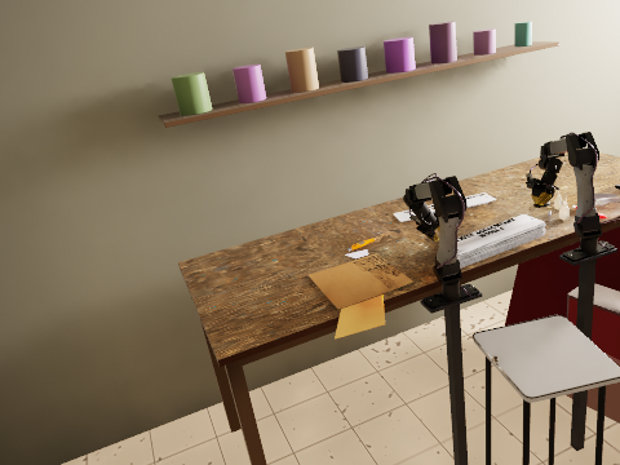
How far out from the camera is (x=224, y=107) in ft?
8.062

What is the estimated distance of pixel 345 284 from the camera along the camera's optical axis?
6.911 feet

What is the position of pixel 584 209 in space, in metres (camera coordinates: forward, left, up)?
(1.986, -1.050, 0.086)

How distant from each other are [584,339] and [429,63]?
1636mm

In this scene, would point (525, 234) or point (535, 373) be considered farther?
point (525, 234)

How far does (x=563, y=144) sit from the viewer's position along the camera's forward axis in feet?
6.785

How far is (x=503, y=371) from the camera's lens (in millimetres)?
1857

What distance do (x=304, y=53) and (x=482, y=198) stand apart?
114.8cm

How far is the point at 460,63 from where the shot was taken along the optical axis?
2740mm

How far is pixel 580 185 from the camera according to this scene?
1.979 meters

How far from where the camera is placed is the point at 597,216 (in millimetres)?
1985

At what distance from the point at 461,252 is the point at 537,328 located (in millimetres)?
418

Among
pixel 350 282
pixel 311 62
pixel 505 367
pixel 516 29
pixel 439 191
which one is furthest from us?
pixel 516 29

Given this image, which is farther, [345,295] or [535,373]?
[345,295]

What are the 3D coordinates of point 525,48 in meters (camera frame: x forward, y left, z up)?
(2.872, -1.184, 1.013)

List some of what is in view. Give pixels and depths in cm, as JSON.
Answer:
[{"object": "yellow brown sheet", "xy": [375, 317], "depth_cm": 186.7}, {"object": "brown cardboard stencil", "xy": [381, 277], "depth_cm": 211.7}, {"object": "stool", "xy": [543, 349], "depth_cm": 192.6}]

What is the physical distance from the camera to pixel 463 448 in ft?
7.107

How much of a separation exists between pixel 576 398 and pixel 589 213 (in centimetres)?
88.6
